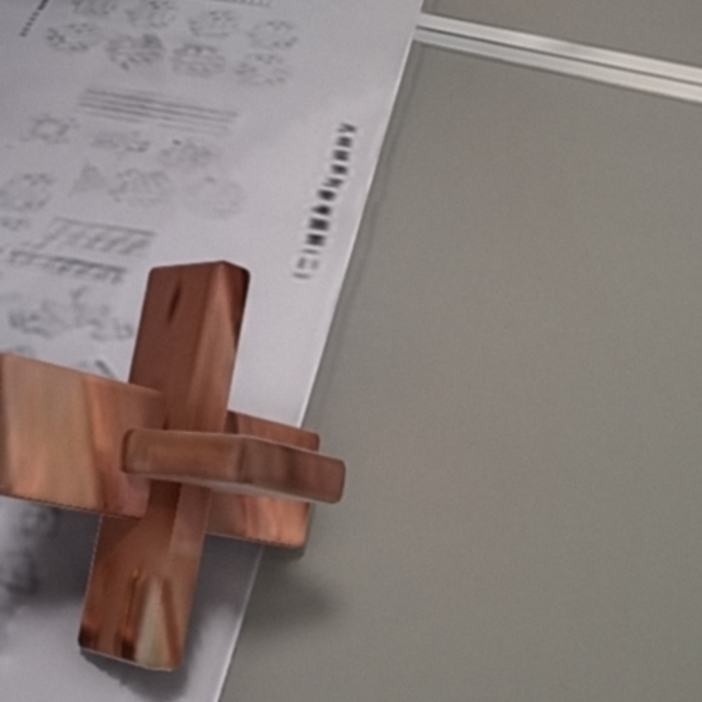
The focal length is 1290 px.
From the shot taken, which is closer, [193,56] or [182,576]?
[182,576]

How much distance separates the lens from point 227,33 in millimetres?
461

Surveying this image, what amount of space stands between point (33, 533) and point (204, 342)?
72mm

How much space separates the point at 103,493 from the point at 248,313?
0.107 m

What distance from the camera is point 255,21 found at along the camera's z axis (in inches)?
18.41

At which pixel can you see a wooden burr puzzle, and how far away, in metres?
(175, 483), 0.268 metres

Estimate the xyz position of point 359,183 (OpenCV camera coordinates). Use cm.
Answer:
(0.3, -5.2, 40.6)

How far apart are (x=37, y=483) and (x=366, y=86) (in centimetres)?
23.2

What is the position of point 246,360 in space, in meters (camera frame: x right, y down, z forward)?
(-0.028, 0.003, 0.350)

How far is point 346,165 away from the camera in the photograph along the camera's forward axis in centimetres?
41.2

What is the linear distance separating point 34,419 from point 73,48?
0.757 ft

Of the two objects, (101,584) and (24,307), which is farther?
(24,307)

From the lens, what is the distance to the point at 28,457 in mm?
254

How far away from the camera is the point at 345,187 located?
1.326 feet

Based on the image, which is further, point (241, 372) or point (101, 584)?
point (241, 372)

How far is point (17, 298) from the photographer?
1.182 feet

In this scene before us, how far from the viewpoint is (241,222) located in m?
0.389

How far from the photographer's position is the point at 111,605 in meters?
0.274
